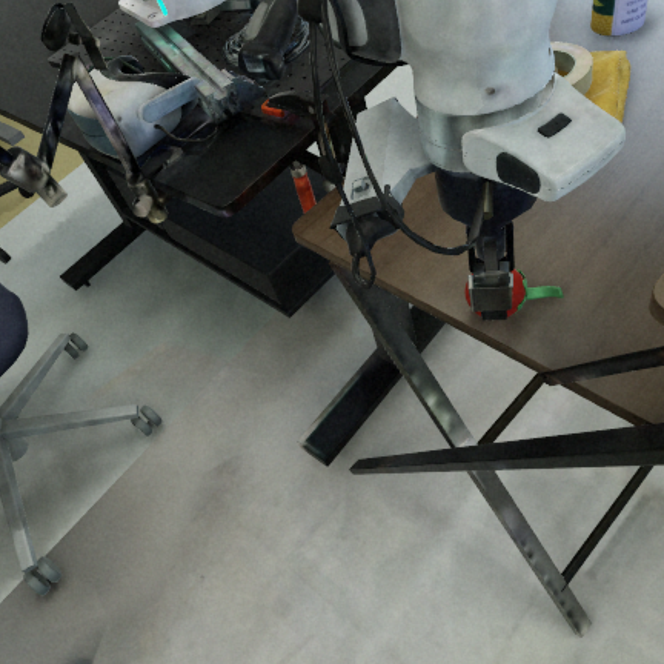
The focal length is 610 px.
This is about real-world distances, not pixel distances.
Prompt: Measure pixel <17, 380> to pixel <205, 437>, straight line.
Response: 0.66 meters

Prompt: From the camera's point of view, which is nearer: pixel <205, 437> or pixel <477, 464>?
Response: pixel <477, 464>

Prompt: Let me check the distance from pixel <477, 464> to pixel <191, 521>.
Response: 0.79 meters

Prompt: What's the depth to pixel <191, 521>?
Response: 1.30 meters

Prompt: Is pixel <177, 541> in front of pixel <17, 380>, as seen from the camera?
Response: yes

